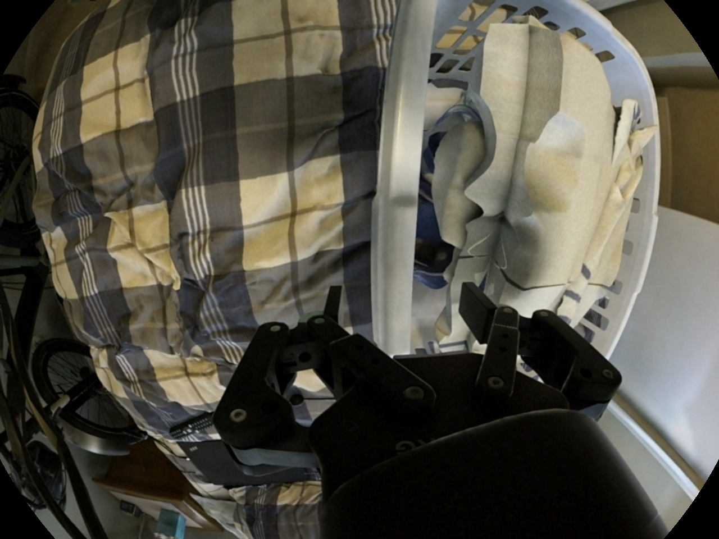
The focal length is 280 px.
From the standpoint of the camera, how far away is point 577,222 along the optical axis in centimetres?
17.8

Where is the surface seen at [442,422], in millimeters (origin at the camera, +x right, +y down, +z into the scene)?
(23, 42, 67)

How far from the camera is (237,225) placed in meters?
0.39

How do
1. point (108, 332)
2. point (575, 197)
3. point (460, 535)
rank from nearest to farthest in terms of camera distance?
point (460, 535), point (575, 197), point (108, 332)

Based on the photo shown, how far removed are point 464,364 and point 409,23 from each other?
20.4cm

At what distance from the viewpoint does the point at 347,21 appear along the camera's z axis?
296mm

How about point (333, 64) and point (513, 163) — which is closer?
point (513, 163)

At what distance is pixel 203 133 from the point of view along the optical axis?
1.098 feet

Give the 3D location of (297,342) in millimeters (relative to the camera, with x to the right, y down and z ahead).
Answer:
(-26, 30, 111)

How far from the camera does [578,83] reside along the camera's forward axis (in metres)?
0.12

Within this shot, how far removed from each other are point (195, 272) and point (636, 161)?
0.58m

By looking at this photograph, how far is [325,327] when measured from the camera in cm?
11.1

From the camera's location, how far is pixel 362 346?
0.09 meters

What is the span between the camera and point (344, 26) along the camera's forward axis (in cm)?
29.8

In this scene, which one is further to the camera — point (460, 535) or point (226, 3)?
point (226, 3)

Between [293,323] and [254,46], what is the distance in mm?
456

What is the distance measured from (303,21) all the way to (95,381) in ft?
4.96
